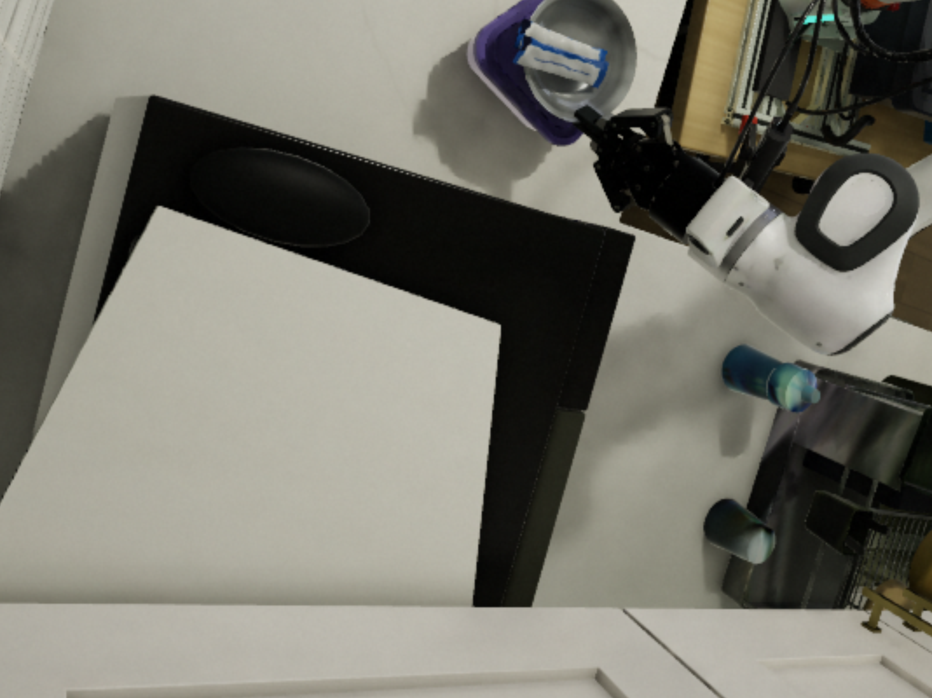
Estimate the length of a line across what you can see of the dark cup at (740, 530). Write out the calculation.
True size ~ 10.6 cm
Endpoints: (707, 514), (774, 547)
Size in pixels = sqrt((774 - 707)**2 + (547 - 514)**2) = 75 px
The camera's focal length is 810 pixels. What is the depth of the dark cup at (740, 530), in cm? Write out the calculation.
Depth = focal length * true size / size in pixels = 810 * 10.6 / 75 = 114.5 cm
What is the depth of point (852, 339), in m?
0.713
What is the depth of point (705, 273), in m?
1.137
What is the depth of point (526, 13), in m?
0.849
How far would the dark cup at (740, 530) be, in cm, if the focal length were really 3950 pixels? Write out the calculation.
Depth = focal length * true size / size in pixels = 3950 * 10.6 / 75 = 558.3 cm
